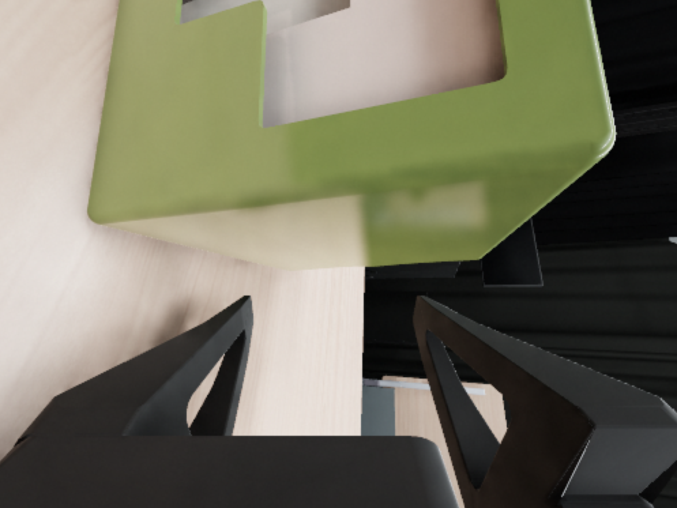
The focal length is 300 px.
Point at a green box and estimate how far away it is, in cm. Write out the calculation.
Position in the image: (331, 44)
Opposite edges: (113, 38), (597, 38)
Apparent size = 597 − 113 = 484 px
Real size ≈ 12.7 cm
Depth = focal length × real size / apparent size = 300 × 12.7 / 484 = 7.9 cm
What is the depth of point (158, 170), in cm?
8.2
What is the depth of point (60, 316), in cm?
8.3
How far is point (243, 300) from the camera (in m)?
0.12
